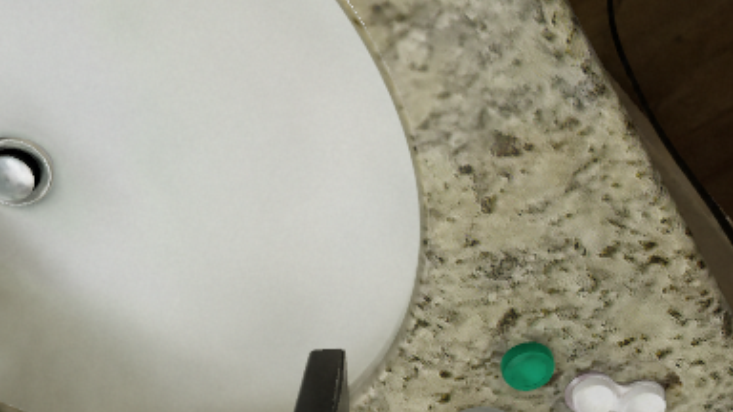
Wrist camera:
Question: Nearer to camera: the drain stopper at pixel (6, 176), or the power cord at pixel (619, 50)? Reply in plain English.
Answer: Comparing the drain stopper at pixel (6, 176) with the power cord at pixel (619, 50), the nearer to the camera is the drain stopper.

Question: Which of the point at (606, 189) and the point at (317, 189) is the camera farther from? Reply in plain English.
Answer: Between the point at (606, 189) and the point at (317, 189), the object deeper in the scene is the point at (317, 189).

Question: What depth does the camera see the point at (457, 365) at? Reply in plain English.
Answer: The point at (457, 365) has a depth from the camera of 20.0in.

Question: What's the camera depth reading for the point at (732, 279)? Reply in plain English.
Answer: The distance from the camera to the point at (732, 279) is 29.3in.

Question: Depth estimate for the point at (315, 84), please. Reply in plain English.
Answer: The point at (315, 84) appears at a camera distance of 20.3in.

Question: Compute the depth of the point at (401, 113) in camera coordinates. Reply in plain English.
Answer: The point at (401, 113) lies at roughly 16.8in from the camera.

Question: Distance, the power cord at pixel (619, 50) to the drain stopper at pixel (6, 176)? Reply in plain English.
Answer: From the power cord at pixel (619, 50) to the drain stopper at pixel (6, 176) it is 29.4in.

Question: How far away from the viewer does the point at (237, 170) sit? Reply in plain English.
Answer: The camera sees the point at (237, 170) at a depth of 23.0in.

